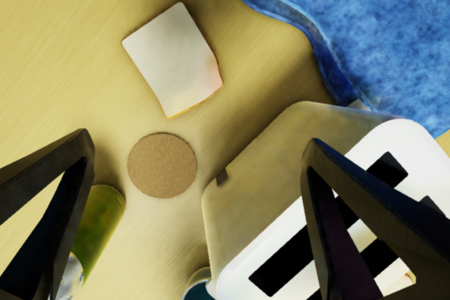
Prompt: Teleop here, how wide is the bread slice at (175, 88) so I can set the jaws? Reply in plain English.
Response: Maybe 10 centimetres.

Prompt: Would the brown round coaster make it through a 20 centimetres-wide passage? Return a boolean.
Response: true

